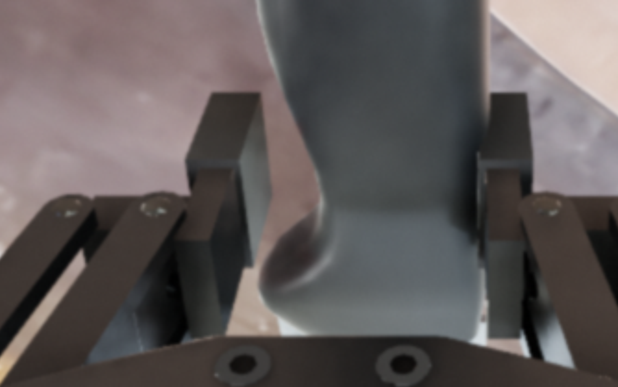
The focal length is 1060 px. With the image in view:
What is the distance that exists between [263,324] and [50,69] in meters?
0.088

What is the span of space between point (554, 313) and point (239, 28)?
0.133 m

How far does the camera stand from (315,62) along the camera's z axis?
0.414 ft

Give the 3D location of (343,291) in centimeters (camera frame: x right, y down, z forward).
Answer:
(0.5, 1.4, 15.4)

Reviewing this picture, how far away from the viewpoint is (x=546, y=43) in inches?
8.26

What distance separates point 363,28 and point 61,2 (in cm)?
12.6

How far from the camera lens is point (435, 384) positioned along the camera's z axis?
9.9 cm

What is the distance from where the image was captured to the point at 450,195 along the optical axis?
5.47 inches

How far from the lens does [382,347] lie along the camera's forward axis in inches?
4.07

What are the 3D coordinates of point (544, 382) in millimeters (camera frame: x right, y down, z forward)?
(22, 17, 98)

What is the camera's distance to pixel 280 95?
0.775 ft

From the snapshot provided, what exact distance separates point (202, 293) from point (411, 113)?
0.108 ft

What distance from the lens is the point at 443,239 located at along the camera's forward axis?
14.4 cm

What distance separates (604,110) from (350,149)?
0.343 ft

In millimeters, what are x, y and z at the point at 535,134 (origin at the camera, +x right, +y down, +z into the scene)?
(50, -13, 230)

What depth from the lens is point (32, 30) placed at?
0.237 meters

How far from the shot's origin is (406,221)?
0.143 metres
